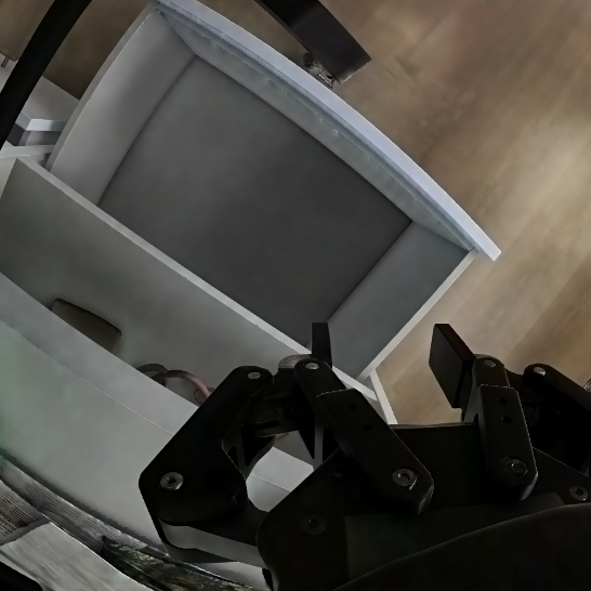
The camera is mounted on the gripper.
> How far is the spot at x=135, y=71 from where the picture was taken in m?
about 0.398 m
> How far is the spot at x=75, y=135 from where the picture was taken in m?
about 0.375 m
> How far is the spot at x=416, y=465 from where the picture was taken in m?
about 0.069 m
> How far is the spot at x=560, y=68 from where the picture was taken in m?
about 0.628 m
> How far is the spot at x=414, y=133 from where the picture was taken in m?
about 0.696 m
